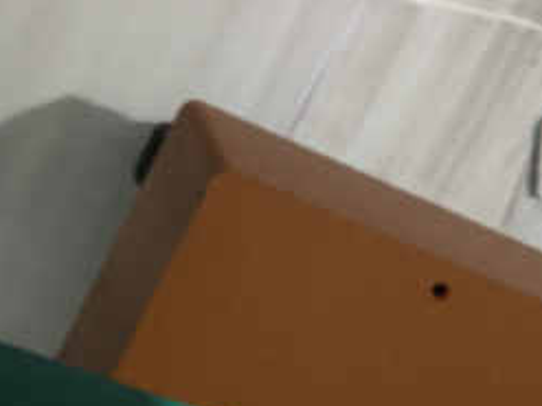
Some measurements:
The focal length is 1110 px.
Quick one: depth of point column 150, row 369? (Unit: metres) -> ~0.670m
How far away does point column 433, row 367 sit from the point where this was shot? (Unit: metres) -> ~0.709m
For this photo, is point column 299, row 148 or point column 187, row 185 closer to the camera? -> Point column 187, row 185
